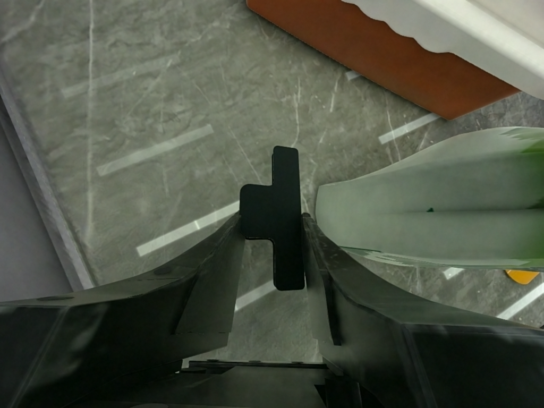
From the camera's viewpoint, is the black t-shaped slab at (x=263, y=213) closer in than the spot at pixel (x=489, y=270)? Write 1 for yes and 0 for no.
1
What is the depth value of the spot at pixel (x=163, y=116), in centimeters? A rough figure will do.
That's 23 centimeters.
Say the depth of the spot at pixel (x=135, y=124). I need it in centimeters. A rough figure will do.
About 23 centimeters from the camera.
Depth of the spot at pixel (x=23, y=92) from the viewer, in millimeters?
Close to 214 millimeters.
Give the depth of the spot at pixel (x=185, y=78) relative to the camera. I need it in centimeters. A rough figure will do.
Somewhere near 24 centimeters.
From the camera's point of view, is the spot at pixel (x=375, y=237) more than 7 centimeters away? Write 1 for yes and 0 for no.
1
